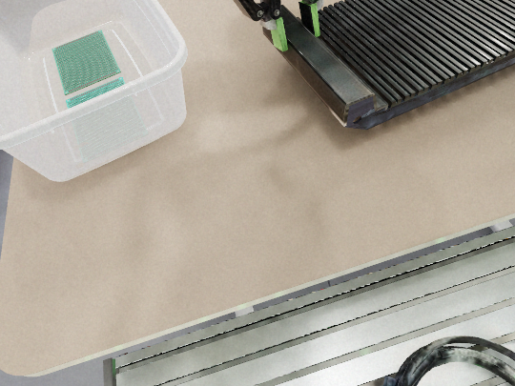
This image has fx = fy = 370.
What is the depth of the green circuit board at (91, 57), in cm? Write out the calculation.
Actual span ≈ 8.0 cm
Edge pixels: (58, 72), (110, 50)
Span in pixels = √((110 - 58)² + (72 - 50)²) = 56 px
Distance = focal length · actual span / span in pixels = 370 · 8.0 / 56 = 52.9 cm
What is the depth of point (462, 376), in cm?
36.8
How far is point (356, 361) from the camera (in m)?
0.389
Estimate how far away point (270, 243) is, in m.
0.340
